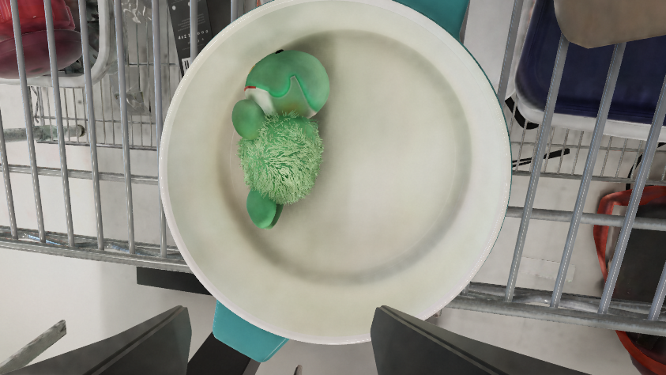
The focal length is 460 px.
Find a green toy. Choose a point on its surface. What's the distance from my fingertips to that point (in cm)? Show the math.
Where the fingertips would meet: pixel (281, 317), depth ~ 12.3 cm
Green toy: pixel (284, 83), depth ~ 17.7 cm
Ahead = object depth - fingertip depth = 17.7 - 12.3 = 5.4 cm
Right of the fingertips ~ 0.3 cm
Down from the fingertips ~ -8.3 cm
Distance = sqrt(ahead**2 + right**2 + down**2) = sqrt(5.4**2 + 0.3**2 + (-8.3)**2) = 9.9 cm
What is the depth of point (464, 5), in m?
0.14
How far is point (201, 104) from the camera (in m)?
0.19
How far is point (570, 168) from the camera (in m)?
0.82
